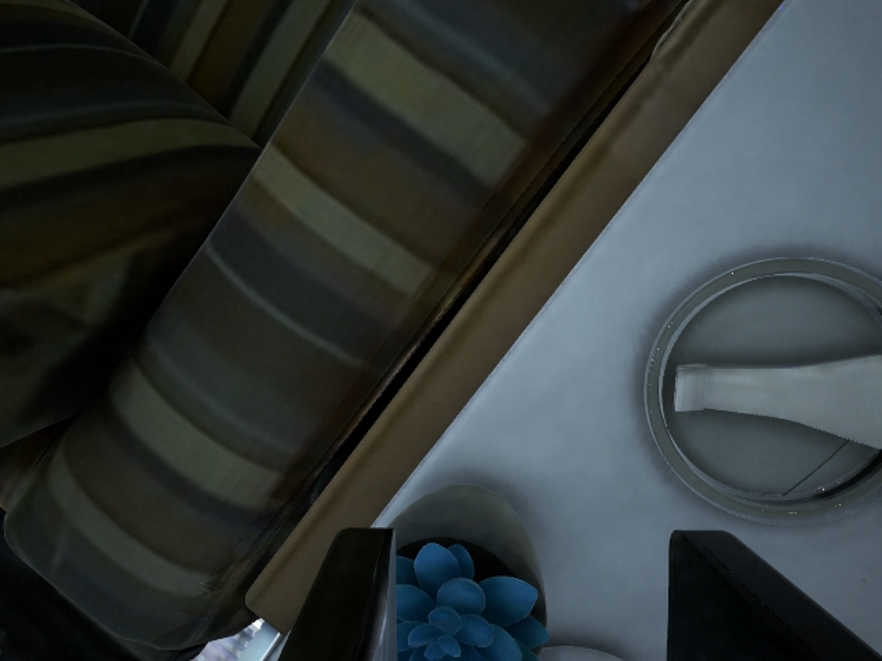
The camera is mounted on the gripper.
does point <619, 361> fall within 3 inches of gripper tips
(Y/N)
N

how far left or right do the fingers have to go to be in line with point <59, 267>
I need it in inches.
Left 7.3 inches

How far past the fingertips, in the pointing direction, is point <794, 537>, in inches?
5.2 inches

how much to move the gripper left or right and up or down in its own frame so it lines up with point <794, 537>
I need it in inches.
Right 4.6 inches and down 2.0 inches

